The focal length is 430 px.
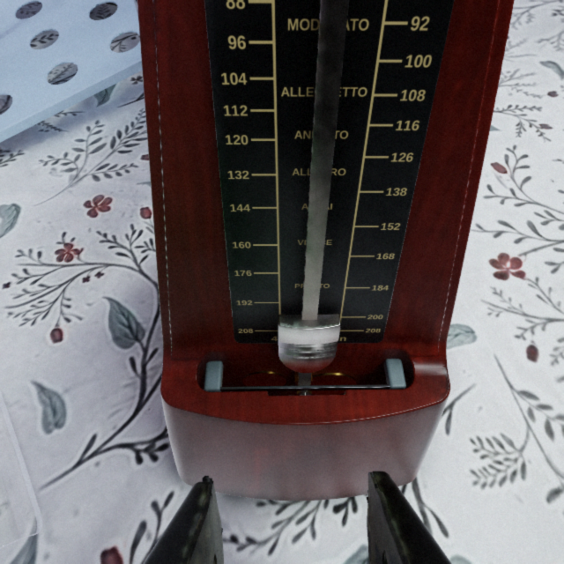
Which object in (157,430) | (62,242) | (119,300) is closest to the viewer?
(157,430)

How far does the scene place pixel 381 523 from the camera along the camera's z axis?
0.08m

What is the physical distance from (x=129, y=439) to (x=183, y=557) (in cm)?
11.6

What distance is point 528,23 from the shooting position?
0.38 metres

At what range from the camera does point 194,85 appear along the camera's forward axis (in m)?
0.07

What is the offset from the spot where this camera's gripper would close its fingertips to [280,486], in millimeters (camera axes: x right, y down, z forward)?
(-3, 23, 54)

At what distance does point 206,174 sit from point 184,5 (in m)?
0.03

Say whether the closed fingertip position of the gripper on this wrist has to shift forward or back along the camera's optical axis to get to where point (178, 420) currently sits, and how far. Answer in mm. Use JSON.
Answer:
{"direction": "forward", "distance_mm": 27}

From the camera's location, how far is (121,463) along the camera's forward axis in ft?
0.55

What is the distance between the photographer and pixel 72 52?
27.2 centimetres

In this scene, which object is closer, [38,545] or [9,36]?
[38,545]

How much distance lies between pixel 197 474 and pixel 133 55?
9.53 inches

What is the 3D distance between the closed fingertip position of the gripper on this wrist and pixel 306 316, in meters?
0.04

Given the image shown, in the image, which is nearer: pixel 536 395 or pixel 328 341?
pixel 328 341

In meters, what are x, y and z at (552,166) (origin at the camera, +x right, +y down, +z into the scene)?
(0.170, -0.073, 0.270)

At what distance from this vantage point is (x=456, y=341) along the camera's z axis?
0.652 feet

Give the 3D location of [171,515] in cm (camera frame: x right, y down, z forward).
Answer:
(-4.1, 8.6, 15.7)

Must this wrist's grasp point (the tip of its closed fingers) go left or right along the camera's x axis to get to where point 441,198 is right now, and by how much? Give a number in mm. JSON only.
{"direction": "right", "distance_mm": 29}

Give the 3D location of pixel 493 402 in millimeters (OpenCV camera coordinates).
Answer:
(90, 51, 182)

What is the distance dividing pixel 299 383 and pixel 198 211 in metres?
0.06

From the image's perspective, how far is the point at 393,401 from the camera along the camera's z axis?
116 millimetres

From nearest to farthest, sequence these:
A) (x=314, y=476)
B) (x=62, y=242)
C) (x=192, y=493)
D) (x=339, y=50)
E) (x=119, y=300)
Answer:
(x=339, y=50), (x=192, y=493), (x=314, y=476), (x=119, y=300), (x=62, y=242)

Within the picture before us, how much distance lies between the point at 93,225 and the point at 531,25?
1.323 ft

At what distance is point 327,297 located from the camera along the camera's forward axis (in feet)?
0.34

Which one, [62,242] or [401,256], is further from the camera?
[62,242]

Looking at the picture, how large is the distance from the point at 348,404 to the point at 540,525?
102 millimetres

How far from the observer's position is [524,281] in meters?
0.22
